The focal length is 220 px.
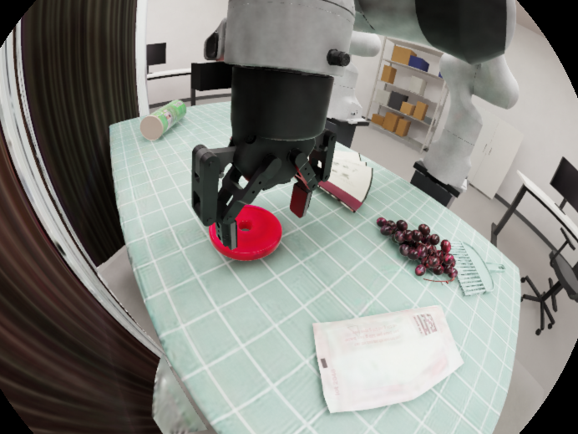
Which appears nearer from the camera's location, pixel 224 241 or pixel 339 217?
pixel 224 241

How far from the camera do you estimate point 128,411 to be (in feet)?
0.79

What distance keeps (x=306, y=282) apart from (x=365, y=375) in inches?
4.91

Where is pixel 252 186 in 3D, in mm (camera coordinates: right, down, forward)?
(-28, -23, 170)

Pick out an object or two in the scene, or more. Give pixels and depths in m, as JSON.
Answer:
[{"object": "light green utensil", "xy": [474, 268], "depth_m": 0.293}, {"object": "green chips can", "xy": [172, 112], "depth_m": 0.535}]

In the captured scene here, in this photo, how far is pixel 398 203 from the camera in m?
0.42

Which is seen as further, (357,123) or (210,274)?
(357,123)

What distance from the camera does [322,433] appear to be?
0.410 feet

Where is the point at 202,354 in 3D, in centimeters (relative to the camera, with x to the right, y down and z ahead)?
(-7.7, 12.6, 16.7)

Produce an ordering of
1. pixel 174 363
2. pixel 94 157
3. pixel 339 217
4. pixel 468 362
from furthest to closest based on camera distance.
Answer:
pixel 94 157, pixel 339 217, pixel 468 362, pixel 174 363

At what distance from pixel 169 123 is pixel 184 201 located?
1.147ft

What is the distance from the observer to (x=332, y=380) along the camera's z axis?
0.16m

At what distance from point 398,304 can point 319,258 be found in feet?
0.39

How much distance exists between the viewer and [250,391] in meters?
0.15

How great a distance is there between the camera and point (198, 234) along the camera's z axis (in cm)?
27.9

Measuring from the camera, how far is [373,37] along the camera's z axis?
56.6 cm

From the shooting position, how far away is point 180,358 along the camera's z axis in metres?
0.16

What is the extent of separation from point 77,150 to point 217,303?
2.733ft
